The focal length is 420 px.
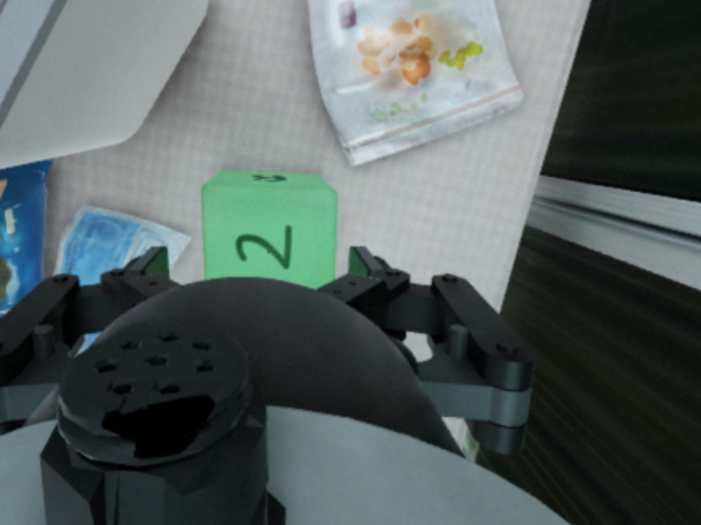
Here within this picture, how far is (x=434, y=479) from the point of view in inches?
1.24

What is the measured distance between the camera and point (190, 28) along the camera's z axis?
21.9 cm

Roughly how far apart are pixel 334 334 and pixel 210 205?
0.167m

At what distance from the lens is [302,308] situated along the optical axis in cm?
6.8

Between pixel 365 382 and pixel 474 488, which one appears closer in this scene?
pixel 474 488

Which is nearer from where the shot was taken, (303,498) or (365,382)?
(303,498)

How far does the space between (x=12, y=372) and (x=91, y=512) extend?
0.346ft

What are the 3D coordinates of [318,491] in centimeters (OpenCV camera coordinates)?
(-0.2, 1.3, 2.6)

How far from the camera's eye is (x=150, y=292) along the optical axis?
11.6cm

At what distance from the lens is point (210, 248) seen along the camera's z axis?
217 millimetres

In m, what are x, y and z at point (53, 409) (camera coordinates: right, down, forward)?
(-0.035, 0.017, 0.046)

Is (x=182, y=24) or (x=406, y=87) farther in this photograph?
(x=406, y=87)

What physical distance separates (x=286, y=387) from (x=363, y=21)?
24.5 centimetres

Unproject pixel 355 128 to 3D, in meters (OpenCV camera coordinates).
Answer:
(0.001, -0.088, 0.270)

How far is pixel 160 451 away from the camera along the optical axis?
0.62 inches

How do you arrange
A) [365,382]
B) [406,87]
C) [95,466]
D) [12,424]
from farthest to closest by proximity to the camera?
[406,87] > [12,424] > [365,382] > [95,466]

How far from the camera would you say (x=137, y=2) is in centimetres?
13.9

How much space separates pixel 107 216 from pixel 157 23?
0.147 meters

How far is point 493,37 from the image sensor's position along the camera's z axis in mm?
264

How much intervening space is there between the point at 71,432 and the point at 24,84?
13.7cm

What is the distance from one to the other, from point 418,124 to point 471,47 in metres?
0.053

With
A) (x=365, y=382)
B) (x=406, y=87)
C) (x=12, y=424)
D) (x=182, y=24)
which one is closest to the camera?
(x=365, y=382)

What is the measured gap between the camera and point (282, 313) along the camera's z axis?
6.4cm
